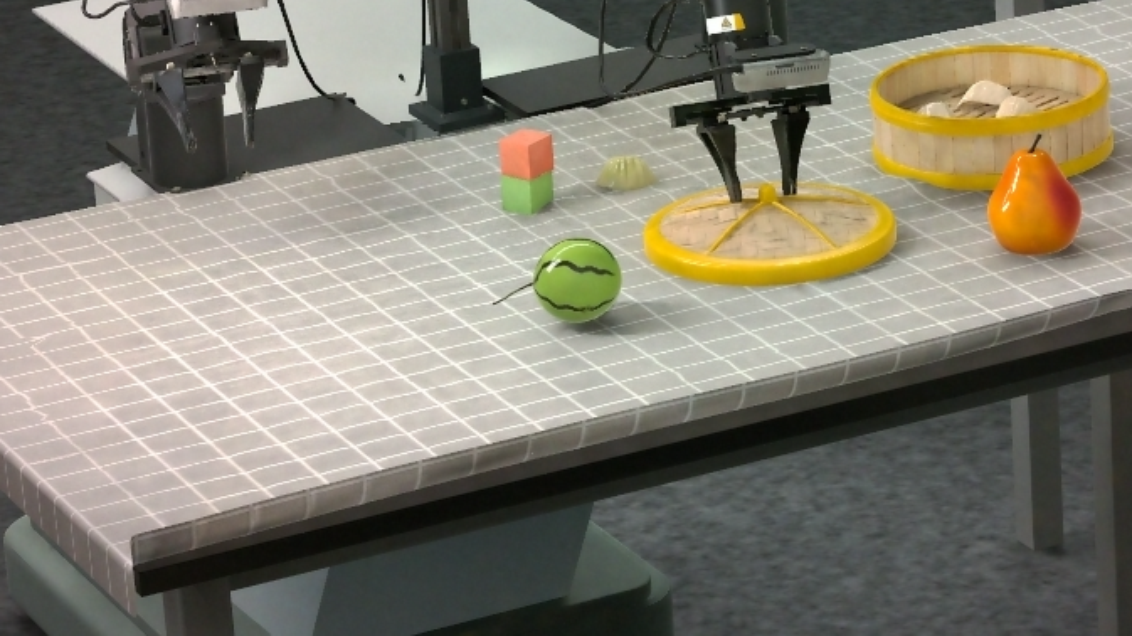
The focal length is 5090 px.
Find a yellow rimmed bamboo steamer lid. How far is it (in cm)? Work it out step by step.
Location: (730, 254)
Opposite edges: (644, 233), (896, 233)
Span in pixels = 896 − 644 = 252 px
Real span ≈ 22.3 cm
Depth = focal length × real span ÷ span in pixels = 5090 × 22.3 ÷ 252 = 450.4 cm
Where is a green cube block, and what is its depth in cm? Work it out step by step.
Location: (513, 196)
Opposite edges: (501, 196), (553, 191)
Span in pixels = √((553 − 501)² + (196 − 191)²) = 52 px
Real span ≈ 4.7 cm
Depth = focal length × real span ÷ span in pixels = 5090 × 4.7 ÷ 52 = 460.1 cm
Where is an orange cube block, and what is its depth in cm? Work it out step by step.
Location: (534, 159)
Opposite edges: (499, 154), (553, 154)
Span in pixels = 553 − 499 = 54 px
Real span ≈ 4.9 cm
Depth = focal length × real span ÷ span in pixels = 5090 × 4.9 ÷ 54 = 461.9 cm
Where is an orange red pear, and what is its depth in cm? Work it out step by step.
Location: (1042, 209)
Opposite edges: (1006, 168), (1058, 250)
Span in pixels = √((1058 − 1006)² + (250 − 168)²) = 97 px
Real span ≈ 8.4 cm
Depth = focal length × real span ÷ span in pixels = 5090 × 8.4 ÷ 97 = 440.8 cm
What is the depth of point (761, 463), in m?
5.975
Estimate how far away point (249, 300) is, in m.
4.447
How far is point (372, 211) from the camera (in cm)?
464.8
